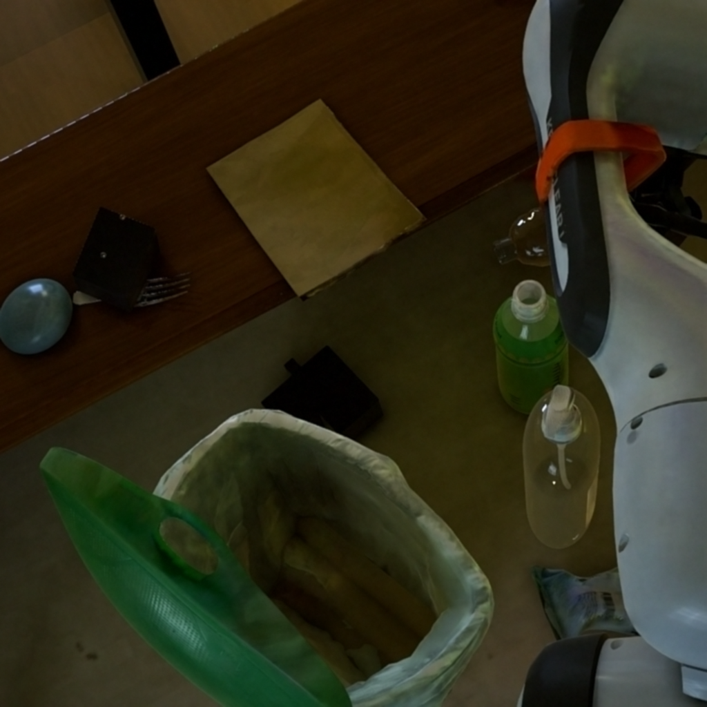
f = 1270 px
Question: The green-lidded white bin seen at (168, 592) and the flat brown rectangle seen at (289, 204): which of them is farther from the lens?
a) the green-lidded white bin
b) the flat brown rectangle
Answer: b

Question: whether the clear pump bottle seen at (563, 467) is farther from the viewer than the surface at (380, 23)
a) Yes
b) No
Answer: b

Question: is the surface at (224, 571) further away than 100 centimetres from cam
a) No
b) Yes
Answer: a

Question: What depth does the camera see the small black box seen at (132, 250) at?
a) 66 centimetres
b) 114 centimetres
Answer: b

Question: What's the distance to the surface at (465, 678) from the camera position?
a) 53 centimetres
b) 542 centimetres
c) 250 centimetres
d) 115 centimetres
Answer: d

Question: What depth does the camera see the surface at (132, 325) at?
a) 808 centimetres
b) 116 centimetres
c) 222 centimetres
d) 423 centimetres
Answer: b

